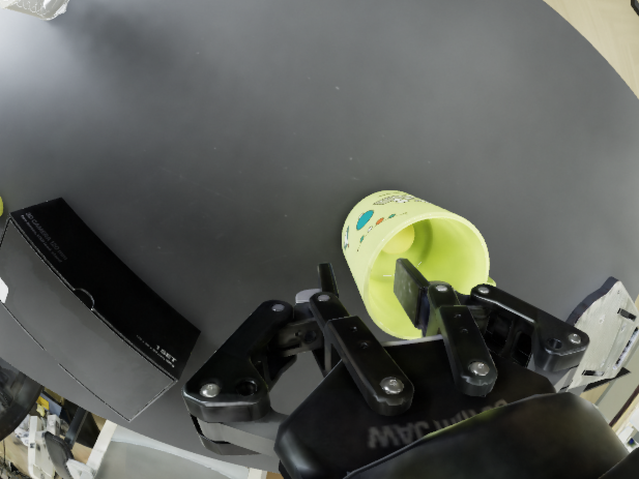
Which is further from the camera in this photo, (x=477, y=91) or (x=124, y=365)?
(x=477, y=91)

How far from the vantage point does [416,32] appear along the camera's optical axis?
0.729 ft

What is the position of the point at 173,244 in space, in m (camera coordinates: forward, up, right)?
(0.260, -0.005, -0.130)

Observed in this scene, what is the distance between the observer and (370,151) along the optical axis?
0.821ft

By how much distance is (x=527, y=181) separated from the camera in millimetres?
269

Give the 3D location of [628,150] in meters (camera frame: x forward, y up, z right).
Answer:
(0.268, 0.114, 0.422)

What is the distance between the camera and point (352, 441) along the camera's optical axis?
0.204 feet

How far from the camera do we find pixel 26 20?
0.171 metres

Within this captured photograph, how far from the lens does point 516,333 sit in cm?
10.4

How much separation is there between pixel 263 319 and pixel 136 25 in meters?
0.274

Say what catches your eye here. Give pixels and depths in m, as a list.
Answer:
- black box [19, 290]: 0.183 m

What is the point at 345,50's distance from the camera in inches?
8.82

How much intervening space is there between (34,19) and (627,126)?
0.729 metres

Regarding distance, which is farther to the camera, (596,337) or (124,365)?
(596,337)

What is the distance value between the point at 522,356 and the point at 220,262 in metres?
0.238

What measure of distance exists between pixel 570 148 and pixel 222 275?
0.390m

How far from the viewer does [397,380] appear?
0.072 metres

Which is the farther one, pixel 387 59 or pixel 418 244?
pixel 418 244
